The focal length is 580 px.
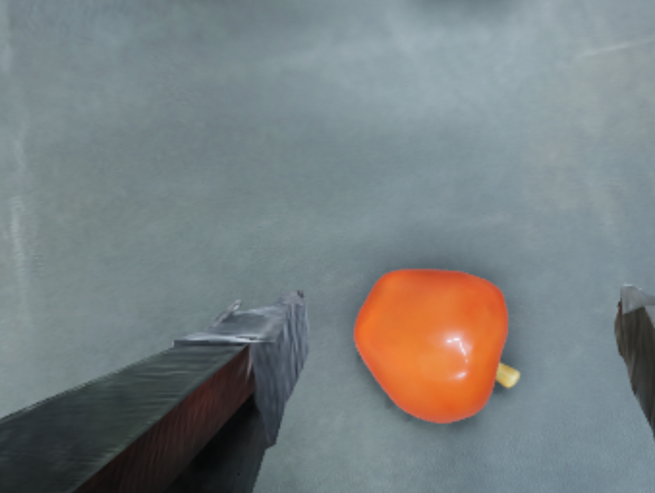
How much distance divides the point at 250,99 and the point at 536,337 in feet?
0.457

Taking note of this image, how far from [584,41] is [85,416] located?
0.668 ft

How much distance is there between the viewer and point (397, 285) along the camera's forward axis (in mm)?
203

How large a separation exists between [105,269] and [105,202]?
0.025 metres

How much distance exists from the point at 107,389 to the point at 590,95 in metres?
0.190

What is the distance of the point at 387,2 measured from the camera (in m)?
0.218

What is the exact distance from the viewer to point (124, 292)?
233mm

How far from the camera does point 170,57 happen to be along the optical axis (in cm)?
23.2

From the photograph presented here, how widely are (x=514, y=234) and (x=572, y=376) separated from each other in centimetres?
5.6

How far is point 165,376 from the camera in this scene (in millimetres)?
90

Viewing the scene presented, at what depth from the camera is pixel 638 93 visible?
201mm

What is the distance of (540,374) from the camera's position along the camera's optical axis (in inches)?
8.13

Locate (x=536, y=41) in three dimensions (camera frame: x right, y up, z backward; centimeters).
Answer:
(8.0, 7.8, -20.8)

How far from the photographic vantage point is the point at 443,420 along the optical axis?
199 millimetres

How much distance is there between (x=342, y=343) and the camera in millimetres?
219

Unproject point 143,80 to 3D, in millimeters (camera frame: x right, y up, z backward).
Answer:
(-67, 63, -233)

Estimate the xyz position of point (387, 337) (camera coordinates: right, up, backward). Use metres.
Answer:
(0.021, -0.030, -0.197)
